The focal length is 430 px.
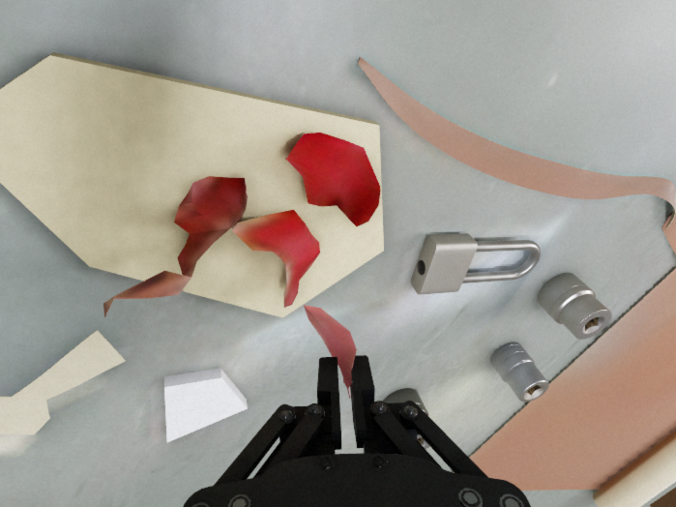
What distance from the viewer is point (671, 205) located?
0.373m

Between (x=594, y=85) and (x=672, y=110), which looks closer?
(x=594, y=85)

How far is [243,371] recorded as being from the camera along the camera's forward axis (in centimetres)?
33.7

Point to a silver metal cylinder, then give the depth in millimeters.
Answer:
(518, 371), 406 millimeters

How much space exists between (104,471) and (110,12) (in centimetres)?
35.5

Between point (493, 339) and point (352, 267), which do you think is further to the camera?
point (493, 339)

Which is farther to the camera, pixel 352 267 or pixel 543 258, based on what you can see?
pixel 543 258

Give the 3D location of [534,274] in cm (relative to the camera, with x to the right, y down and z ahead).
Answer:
(16.9, 1.7, 37.4)

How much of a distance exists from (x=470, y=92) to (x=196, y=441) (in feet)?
1.147

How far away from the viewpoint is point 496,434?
54.5 cm

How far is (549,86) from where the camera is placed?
0.262 m

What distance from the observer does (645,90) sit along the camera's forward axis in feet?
0.939

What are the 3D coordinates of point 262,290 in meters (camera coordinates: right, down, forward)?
(-0.051, 0.024, 0.284)

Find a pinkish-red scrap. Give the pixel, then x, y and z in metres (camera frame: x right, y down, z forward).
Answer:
(327, 330), at (-0.005, 0.031, 0.174)

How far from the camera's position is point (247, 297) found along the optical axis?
0.931ft

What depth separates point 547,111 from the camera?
27.3cm

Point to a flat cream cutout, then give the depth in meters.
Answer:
(14, 412), 0.293 meters

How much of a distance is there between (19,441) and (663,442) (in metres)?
0.915

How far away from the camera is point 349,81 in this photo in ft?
0.729

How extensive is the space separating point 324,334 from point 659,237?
1.225ft
